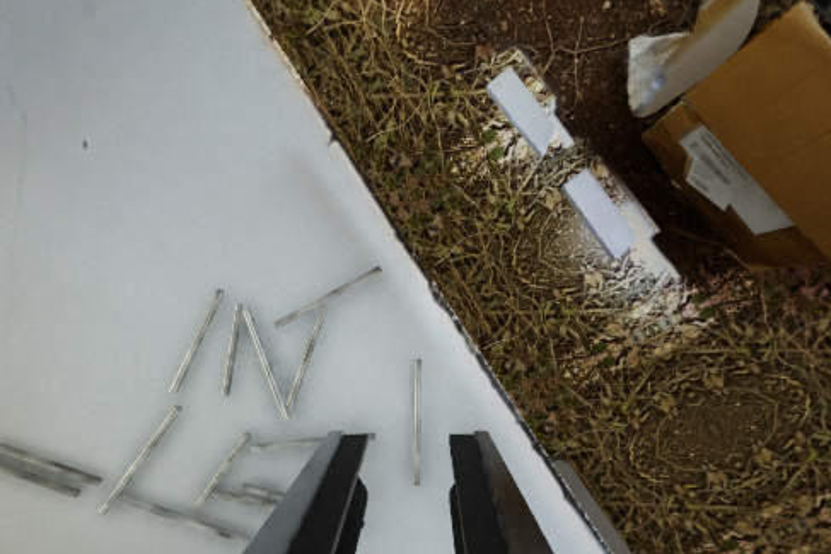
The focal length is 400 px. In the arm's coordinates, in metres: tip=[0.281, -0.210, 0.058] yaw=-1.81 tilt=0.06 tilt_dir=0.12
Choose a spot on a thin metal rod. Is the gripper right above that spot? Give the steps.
Thin metal rod: pixel (418, 455)
Where the gripper would land: (413, 429)
Error right in the picture: about 0.002 m
Error up in the picture: about -0.009 m
Picture right, in the arm's axes = (cos(yaw), sin(yaw)) = (cos(-1.81), sin(-1.81)) = (-0.237, -0.972)
Picture up, in the arm's axes = (-sin(yaw), cos(yaw)) = (0.972, -0.237)
Move = error right * picture right + error up * picture up = 0.002 * (-0.237, -0.972) + (-0.009) * (0.972, -0.237) = (-0.009, 0.000) m
Goal = tip + move = (0.281, -0.210) + (-0.009, 0.000) = (0.272, -0.210) m
Length of the move = sqrt((-0.009)^2 + 0.000^2) = 0.009 m
Lined up (within 0.02 m)? 0.009 < 0.02, so yes
